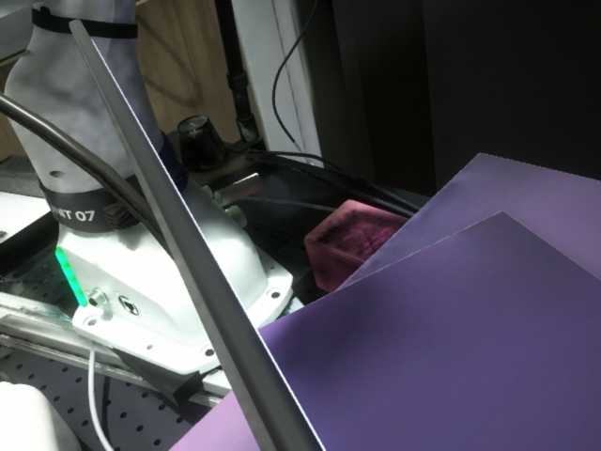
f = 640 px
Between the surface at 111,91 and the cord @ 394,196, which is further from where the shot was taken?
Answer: the cord @ 394,196
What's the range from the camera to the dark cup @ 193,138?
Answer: 88.2 centimeters
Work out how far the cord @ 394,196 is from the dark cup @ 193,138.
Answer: 30.7 centimeters
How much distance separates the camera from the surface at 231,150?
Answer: 92.9 centimeters
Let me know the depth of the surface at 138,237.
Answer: 52.7 centimeters
